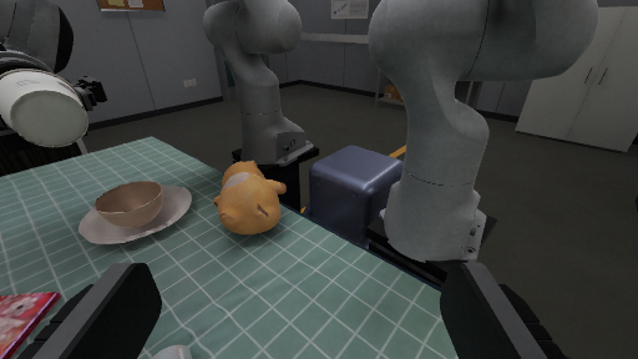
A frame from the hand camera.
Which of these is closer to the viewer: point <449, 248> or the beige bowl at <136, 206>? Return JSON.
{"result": "point <449, 248>"}

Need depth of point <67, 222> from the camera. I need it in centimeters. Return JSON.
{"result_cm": 58.4}

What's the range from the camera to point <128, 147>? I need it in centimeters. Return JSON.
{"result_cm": 92.3}

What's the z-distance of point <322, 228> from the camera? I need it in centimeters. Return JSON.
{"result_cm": 56.4}

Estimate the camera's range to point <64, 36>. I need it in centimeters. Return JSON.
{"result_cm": 44.3}

